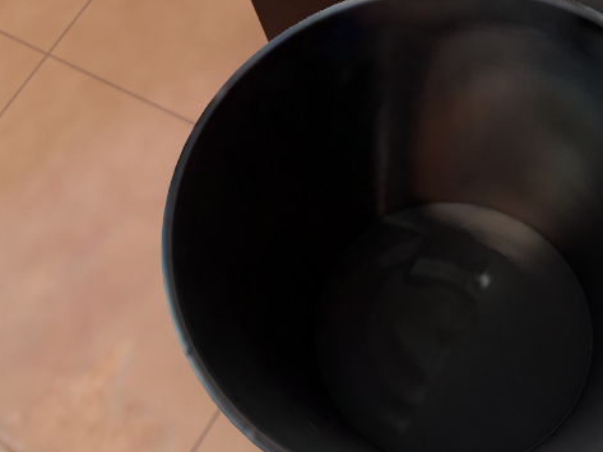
Operator: From the black bucket @ 555,217, how far is point 33,394 in centimeters? Roughly is fine.
Robot: ~52 cm
Operator: How much extra distance from the camera does point 33,394 have compared with the black bucket @ 555,217 in centimeters? Roughly is fine.
Robot: ~10 cm
Operator: how far is point 225,35 from point 474,276 in real life
In centimeters, please. Roughly is fine.
Robot: ~41 cm
Operator: Depth to point 333,376, please. In centimeters, please. Roughly is fine.
Robot: ~60 cm
Operator: Compute the depth difference, point 225,35 minus point 153,296. In centimeters, please. Roughly is fine.
Robot: ~12 cm
Operator: Give me the depth of point 474,276. In centimeters, please. Roughly is fine.
Robot: ~60 cm
Operator: distance camera point 339,341
In centimeters, please. Roughly is fine.
Robot: ~61 cm
